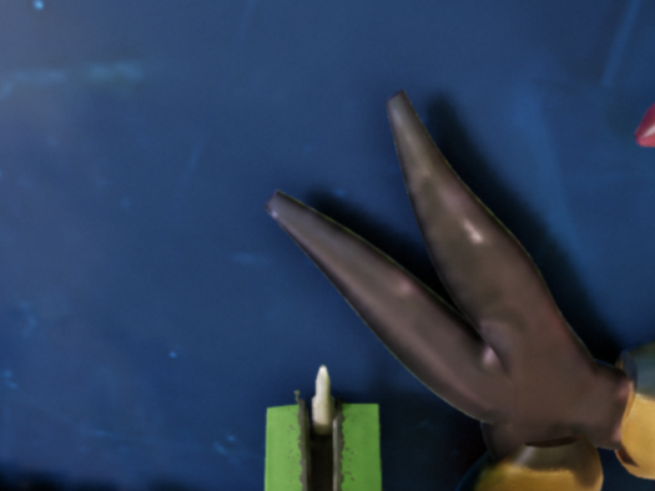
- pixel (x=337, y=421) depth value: 15 centimeters.
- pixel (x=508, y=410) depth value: 15 centimeters.
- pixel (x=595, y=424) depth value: 15 centimeters.
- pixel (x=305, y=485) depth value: 13 centimeters.
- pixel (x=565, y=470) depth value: 15 centimeters.
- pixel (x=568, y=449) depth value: 15 centimeters.
